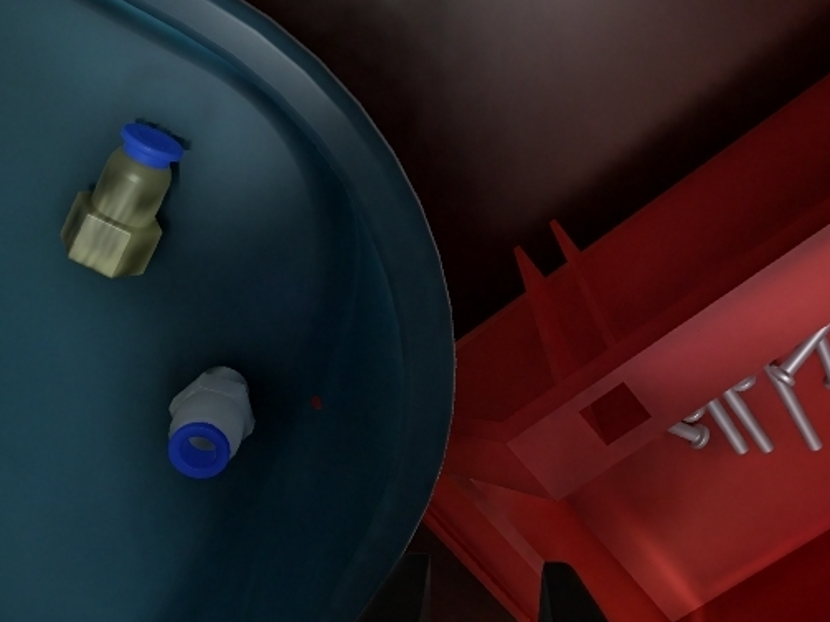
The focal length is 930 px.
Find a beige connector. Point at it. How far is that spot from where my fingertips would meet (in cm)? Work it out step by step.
Where the fingertips would meet: at (484, 598), depth ≈ 10.8 cm
Beige connector: at (99, 231), depth ≈ 15.4 cm
Forward = object depth - fingertip depth = 15.4 - 10.8 = 4.6 cm
Right of the fingertips ≈ -6.0 cm
Down from the fingertips ≈ -4.5 cm
Distance = √(forward² + right² + down²) = √(4.6² + (-6.0)² + (-4.5)²) = 8.8 cm
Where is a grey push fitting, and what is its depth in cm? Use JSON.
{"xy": [215, 416], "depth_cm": 16.1}
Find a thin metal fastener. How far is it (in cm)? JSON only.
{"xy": [743, 411], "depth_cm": 18.0}
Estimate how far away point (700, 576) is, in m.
0.197
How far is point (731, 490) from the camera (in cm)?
19.0
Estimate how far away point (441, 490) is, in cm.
16.3
